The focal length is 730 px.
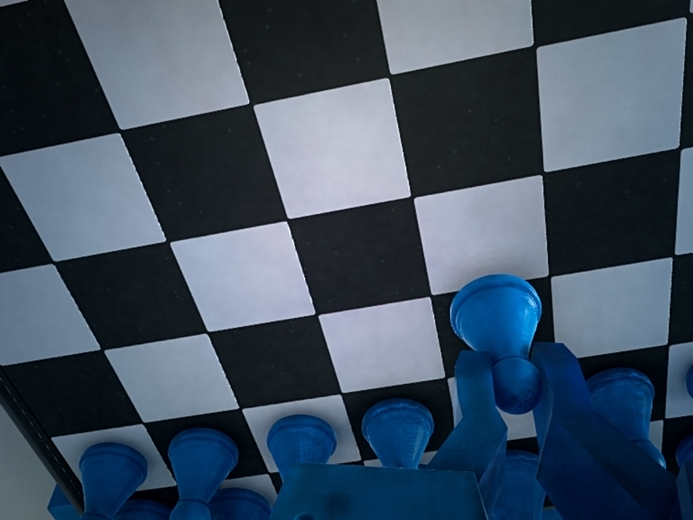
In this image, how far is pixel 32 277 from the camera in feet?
0.434

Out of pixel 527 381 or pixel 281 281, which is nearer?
pixel 527 381

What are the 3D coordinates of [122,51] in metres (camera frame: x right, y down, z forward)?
(-0.033, -0.031, 0.107)

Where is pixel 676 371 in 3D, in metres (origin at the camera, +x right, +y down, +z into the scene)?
(0.066, 0.022, 0.146)

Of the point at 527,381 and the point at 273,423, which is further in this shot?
the point at 273,423

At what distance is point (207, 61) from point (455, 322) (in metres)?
0.057

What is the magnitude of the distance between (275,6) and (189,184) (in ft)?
0.109

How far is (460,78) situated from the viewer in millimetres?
110

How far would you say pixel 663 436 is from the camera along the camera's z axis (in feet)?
0.516

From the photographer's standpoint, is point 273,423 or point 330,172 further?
point 273,423

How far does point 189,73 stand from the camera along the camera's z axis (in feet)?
0.359

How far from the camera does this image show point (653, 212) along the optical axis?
0.406 ft

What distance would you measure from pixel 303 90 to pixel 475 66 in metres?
0.026

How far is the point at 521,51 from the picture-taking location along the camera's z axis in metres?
0.107

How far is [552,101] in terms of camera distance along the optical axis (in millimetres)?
112

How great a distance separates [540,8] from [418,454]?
86 mm

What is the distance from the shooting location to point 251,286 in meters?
0.133
